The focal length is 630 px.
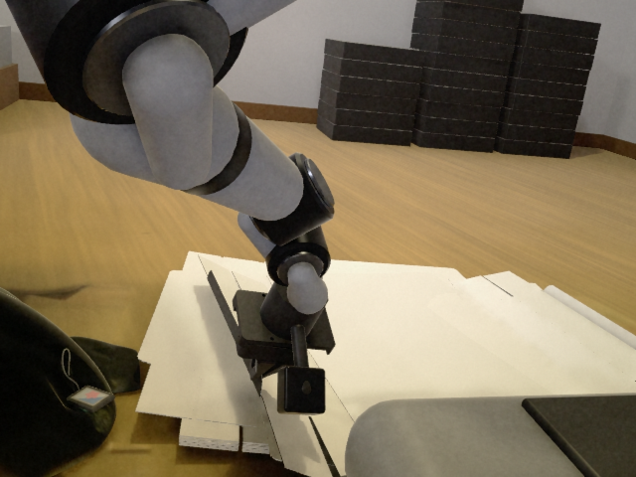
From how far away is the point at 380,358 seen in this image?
0.925m

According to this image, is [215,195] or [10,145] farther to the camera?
[10,145]

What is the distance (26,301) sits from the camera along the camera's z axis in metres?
1.001

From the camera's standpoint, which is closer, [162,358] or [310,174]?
[310,174]

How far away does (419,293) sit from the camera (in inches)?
46.74

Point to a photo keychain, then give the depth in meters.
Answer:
(97,400), 0.712 meters

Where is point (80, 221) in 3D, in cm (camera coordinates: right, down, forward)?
(-52.5, -3.9, 139.5)

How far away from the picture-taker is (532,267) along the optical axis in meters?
1.452

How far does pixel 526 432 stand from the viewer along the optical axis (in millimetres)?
466

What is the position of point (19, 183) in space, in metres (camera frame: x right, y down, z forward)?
(-0.766, -0.142, 1.617)

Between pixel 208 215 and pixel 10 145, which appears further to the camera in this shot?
pixel 10 145

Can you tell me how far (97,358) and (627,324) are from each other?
3.125ft

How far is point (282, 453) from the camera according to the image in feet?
1.992

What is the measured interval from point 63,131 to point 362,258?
1.454 m

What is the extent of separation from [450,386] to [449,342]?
0.457ft

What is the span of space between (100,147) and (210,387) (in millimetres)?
529

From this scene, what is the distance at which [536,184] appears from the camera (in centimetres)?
240.0

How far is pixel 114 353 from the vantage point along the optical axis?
2.800ft
